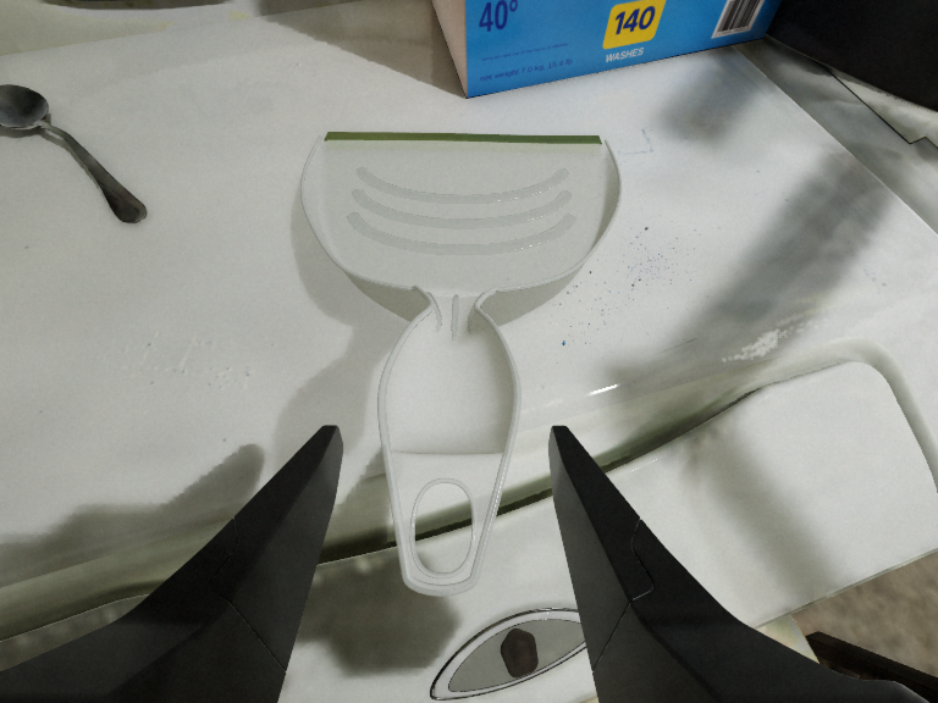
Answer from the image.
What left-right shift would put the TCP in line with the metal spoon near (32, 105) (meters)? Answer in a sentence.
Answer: The lateral shift required before the jaws line up with the metal spoon near (32, 105) is 0.322 meters to the left.
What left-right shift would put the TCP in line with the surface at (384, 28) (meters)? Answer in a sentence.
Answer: The lateral shift required before the jaws line up with the surface at (384, 28) is 0.070 meters to the left.
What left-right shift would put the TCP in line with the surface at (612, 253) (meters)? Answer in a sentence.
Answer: The lateral shift required before the jaws line up with the surface at (612, 253) is 0.096 meters to the right.
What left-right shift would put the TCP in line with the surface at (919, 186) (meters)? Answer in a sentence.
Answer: The lateral shift required before the jaws line up with the surface at (919, 186) is 0.323 meters to the right.
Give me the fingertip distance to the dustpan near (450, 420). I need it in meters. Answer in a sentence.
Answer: The separation between the fingertips and the dustpan near (450, 420) measures 0.008 meters.
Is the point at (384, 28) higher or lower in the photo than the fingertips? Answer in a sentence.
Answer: In the photo, the point at (384, 28) appears higher than the fingertips.
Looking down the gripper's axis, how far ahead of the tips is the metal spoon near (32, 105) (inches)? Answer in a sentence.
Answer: Ignoring sideways offset, the metal spoon near (32, 105) is ahead of the fingertips along the gripper's pointing direction by 11.2 inches.
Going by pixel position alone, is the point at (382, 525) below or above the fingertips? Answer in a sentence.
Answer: In the 2D image, the point at (382, 525) is below the fingertips.
